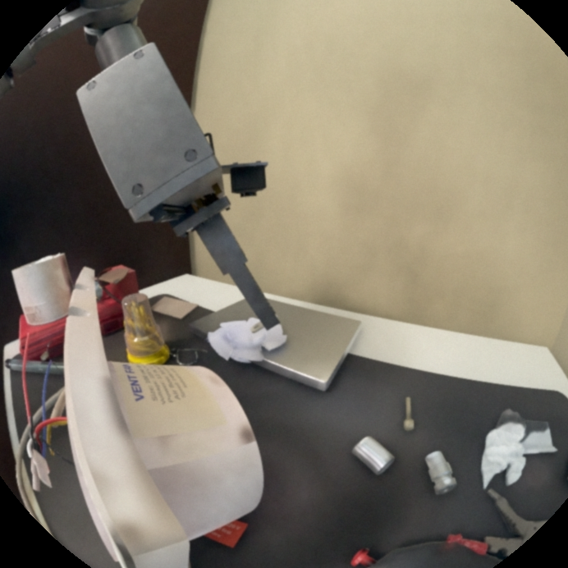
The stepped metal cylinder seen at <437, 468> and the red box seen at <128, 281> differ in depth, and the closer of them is the stepped metal cylinder.
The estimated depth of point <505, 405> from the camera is 15.9 centimeters.
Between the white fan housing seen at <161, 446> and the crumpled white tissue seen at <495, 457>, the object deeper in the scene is the crumpled white tissue.
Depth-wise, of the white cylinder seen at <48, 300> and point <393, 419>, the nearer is point <393, 419>.
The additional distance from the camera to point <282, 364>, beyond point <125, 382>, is 16.5 centimeters.
